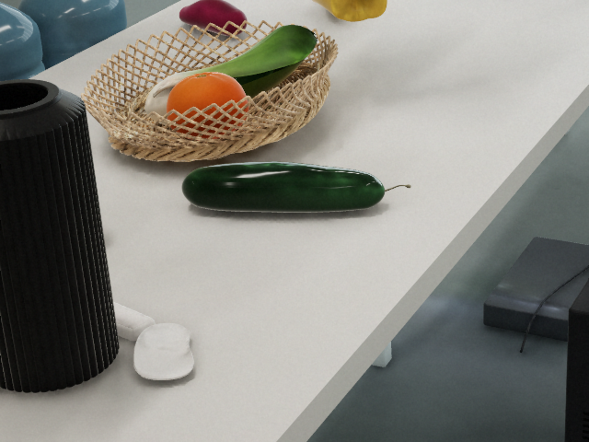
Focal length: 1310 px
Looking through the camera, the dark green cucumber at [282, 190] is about 109 cm away.
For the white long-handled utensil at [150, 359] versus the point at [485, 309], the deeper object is the point at [485, 309].
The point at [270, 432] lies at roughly 82 cm from the camera.
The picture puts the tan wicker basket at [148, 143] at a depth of 119 cm.
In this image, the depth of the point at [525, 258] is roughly 252 cm.
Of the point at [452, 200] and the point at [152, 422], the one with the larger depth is the point at [452, 200].
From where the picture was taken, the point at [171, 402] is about 86 cm away.
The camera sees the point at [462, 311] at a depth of 245 cm.
